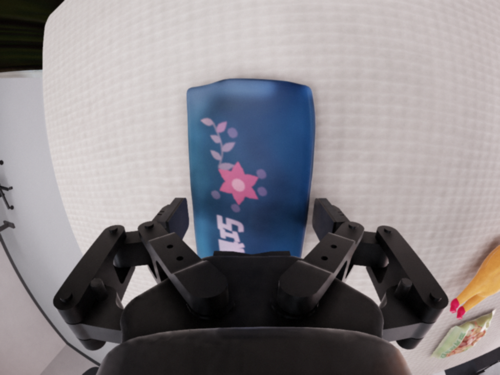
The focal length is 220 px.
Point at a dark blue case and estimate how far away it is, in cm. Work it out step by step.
Location: (269, 200)
Endpoints: (189, 168), (313, 167)
Apparent size = √((313 - 189)² + (168 - 167)²) = 124 px
True size ≈ 8.0 cm
Depth = focal length · true size / apparent size = 220 · 8.0 / 124 = 14.2 cm
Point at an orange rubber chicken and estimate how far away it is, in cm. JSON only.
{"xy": [470, 293], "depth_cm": 12.0}
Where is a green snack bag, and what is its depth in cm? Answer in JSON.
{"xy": [448, 343], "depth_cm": 16.3}
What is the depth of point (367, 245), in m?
0.10
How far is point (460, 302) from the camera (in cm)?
12.7
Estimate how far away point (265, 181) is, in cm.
13.9
